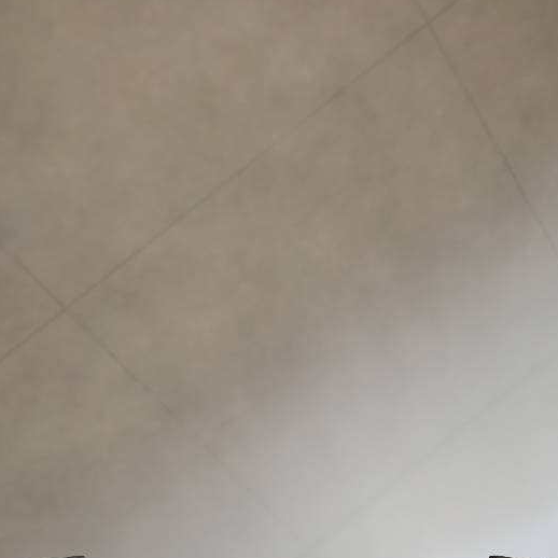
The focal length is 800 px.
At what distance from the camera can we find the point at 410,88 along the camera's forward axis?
3.488ft

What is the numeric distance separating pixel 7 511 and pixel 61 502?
0.245 ft

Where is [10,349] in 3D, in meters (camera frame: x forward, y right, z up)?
(1.044, -0.350, -0.091)

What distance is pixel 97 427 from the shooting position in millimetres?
1130

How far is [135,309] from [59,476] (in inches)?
10.78

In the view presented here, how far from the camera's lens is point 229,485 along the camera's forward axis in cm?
124.2

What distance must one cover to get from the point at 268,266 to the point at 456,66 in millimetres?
374

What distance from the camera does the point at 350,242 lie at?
113.2cm

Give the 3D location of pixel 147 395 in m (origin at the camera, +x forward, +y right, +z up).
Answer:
(1.134, -0.186, -0.164)

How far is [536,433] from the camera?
139.8cm

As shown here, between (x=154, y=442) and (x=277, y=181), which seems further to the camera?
(x=154, y=442)

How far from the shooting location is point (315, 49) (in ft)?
3.283

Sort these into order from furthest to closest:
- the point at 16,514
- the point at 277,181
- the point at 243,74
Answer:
the point at 16,514
the point at 277,181
the point at 243,74

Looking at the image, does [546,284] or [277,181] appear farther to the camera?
[546,284]

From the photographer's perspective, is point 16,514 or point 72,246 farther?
point 16,514

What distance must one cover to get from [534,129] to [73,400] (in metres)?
0.755

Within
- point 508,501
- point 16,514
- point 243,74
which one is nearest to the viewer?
point 243,74

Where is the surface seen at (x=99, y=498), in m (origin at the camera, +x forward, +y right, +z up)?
(1.180, -0.261, -0.317)

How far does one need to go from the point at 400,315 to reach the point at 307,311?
0.494 ft

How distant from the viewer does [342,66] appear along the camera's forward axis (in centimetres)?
102.1

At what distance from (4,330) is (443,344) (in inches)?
25.60

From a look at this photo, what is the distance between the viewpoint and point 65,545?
3.922ft

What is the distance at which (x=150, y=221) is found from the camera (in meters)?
1.029
